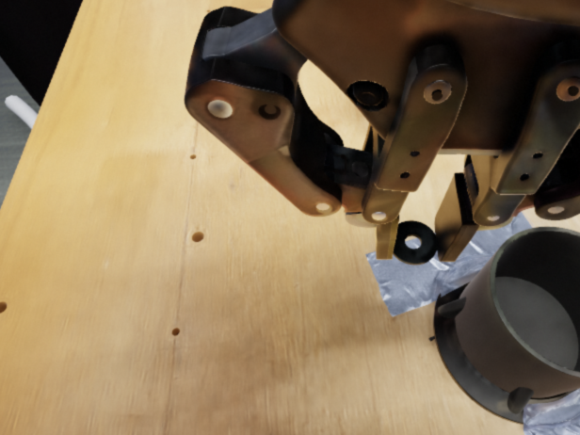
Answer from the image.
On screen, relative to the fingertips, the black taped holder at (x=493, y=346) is lower.
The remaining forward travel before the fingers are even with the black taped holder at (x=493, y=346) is 2 inches.
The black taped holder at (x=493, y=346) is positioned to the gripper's right.
